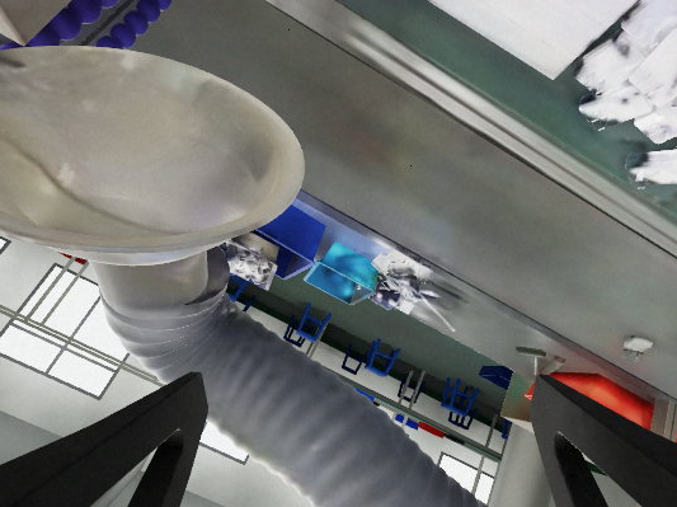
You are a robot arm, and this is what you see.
What is the separation between the fingertips and the fume hood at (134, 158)? (Unit: metres) Format: JSON Answer: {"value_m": 0.242}
depth of the plug housing at (619, 51)
(Unit: metres) Format: JSON Answer: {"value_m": 0.351}
vertical offset of the plug housing at (619, 51) from the tool axis in the gripper's own frame? (Unit: metres) Format: JSON Use signs: + is up. Answer: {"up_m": 0.098}
